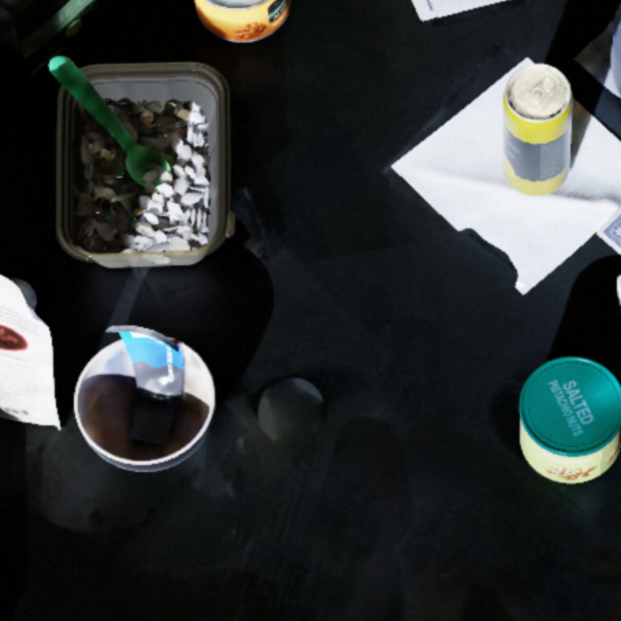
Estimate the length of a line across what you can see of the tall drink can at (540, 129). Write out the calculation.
Physical span: about 5.7 cm
Opposite edges: (503, 129), (571, 130)
Span in the image = sqrt((571 - 503)^2 + (130 - 129)^2) = 68 px
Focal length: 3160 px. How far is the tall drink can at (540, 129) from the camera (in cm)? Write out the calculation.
Depth = focal length * physical span / span in the image = 3160 * 5.7 / 68 = 264.9 cm
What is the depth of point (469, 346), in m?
2.66
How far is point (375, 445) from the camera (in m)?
2.62
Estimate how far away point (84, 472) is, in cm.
260.6
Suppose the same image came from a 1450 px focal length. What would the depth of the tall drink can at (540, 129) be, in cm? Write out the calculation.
Depth = focal length * physical span / span in the image = 1450 * 5.7 / 68 = 121.5 cm
